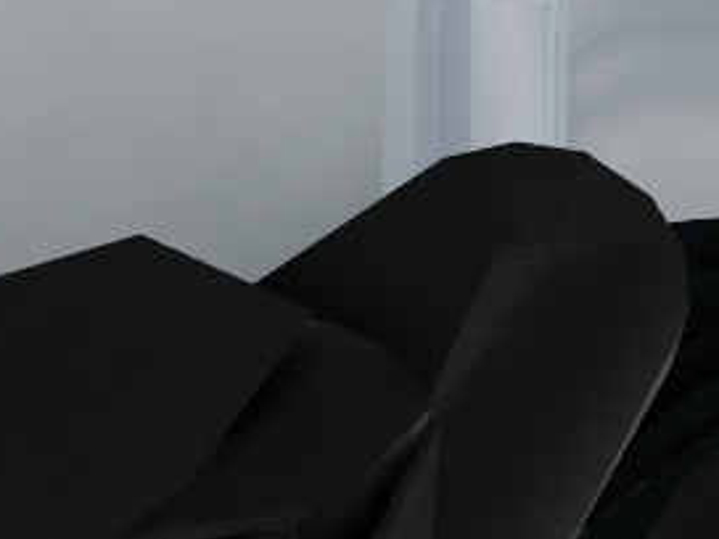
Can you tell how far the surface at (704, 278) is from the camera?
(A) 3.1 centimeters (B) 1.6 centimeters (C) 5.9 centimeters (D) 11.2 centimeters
(D)

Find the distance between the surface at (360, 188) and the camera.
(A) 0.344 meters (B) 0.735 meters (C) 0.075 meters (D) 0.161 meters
(D)

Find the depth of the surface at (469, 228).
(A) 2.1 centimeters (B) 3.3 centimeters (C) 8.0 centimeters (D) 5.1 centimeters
(D)

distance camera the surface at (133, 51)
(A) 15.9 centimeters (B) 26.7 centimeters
(A)

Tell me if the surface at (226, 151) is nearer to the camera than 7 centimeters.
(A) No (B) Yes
(A)

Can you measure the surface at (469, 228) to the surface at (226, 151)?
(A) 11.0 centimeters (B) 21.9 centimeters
(A)

